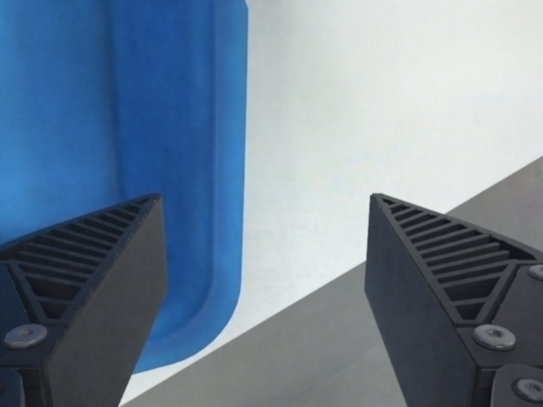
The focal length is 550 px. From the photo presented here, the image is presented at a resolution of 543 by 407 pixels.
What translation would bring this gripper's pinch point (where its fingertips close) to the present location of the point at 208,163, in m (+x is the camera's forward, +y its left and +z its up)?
(0.033, 0.018, 0.021)

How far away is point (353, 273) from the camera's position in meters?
1.302

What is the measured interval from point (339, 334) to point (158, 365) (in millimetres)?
1205

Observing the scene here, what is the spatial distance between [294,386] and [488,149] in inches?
43.55

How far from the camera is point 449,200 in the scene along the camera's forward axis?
0.325 m

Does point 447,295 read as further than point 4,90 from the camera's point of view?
No

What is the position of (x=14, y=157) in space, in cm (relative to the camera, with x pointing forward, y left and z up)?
(21.5, 10.1, 1.8)

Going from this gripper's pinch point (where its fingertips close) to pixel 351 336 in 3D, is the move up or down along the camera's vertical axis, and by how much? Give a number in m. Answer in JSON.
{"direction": "down", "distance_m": 0.322}

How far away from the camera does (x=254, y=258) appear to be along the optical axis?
0.278 metres

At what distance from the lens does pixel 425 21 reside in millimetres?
283

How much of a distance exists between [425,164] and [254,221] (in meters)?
0.107

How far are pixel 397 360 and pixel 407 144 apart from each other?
21.3 centimetres

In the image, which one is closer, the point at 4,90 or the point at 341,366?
the point at 4,90

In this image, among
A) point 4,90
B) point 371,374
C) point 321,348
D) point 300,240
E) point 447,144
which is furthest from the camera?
point 371,374

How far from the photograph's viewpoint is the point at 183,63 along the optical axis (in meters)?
0.175

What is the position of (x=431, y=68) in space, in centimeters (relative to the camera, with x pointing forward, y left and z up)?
(29.3, -8.6, 7.3)

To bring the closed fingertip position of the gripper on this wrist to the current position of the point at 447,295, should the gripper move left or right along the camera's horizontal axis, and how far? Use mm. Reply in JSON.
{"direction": "right", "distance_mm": 29}

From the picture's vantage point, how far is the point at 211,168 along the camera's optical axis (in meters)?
0.171

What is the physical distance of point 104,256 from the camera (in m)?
0.097

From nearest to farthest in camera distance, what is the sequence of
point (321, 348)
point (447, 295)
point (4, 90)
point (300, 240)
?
point (447, 295) → point (4, 90) → point (300, 240) → point (321, 348)

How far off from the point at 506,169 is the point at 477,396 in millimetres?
302

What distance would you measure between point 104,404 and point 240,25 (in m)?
0.113

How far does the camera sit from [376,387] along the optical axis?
1447 mm

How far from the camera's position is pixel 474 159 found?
1.066 ft

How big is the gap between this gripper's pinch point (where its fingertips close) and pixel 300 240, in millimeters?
150

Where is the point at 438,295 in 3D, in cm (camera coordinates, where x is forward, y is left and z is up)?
(8.2, -2.5, -1.4)

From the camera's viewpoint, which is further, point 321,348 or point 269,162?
point 321,348
